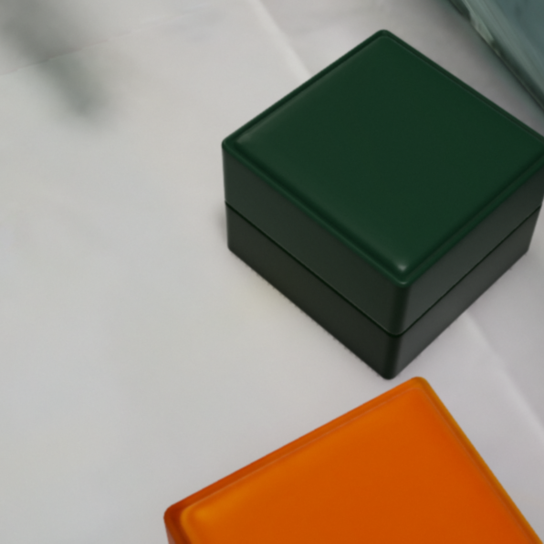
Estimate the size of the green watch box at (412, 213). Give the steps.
True size ≈ 12.8 cm
Edge pixels: (276, 101), (494, 282)
Apparent size = √((494 - 276)² + (282 - 101)²) = 283 px
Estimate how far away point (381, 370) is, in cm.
48.2
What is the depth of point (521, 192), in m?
0.473
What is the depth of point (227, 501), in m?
0.367
